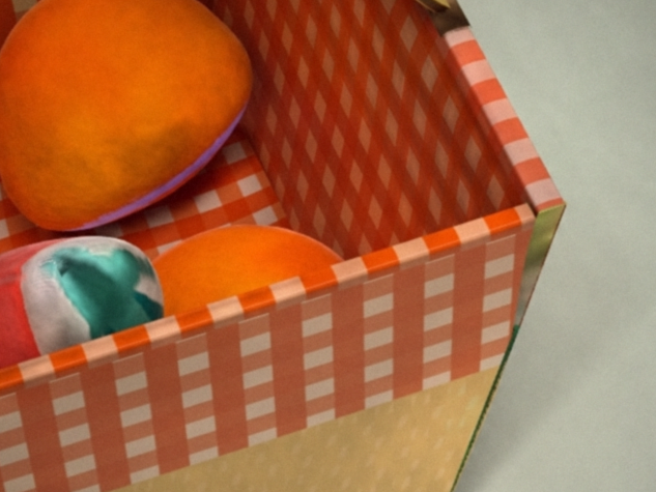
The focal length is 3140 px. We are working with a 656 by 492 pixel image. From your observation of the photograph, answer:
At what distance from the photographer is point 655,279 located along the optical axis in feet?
2.079

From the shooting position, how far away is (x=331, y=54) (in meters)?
0.595

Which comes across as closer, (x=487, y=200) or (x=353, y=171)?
(x=487, y=200)

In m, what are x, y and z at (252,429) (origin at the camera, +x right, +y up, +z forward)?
(-0.013, -0.031, 0.536)

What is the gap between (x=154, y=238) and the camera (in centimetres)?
63.4

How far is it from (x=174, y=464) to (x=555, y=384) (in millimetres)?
107

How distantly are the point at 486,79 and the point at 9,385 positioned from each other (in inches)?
3.93

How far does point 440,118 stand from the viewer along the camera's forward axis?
54.6 centimetres

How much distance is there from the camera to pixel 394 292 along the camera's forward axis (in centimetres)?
51.5

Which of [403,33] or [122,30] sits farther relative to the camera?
[122,30]

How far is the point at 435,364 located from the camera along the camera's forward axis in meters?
0.540

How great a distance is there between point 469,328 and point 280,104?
0.107 metres

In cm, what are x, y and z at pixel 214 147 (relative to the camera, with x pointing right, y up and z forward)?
(-2.2, 1.9, 61.6)

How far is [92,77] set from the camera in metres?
0.606

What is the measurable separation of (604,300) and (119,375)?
0.154 m

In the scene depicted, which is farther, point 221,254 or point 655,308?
point 655,308

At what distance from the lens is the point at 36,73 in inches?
24.02

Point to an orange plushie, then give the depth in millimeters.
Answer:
(104, 112), 605 millimeters
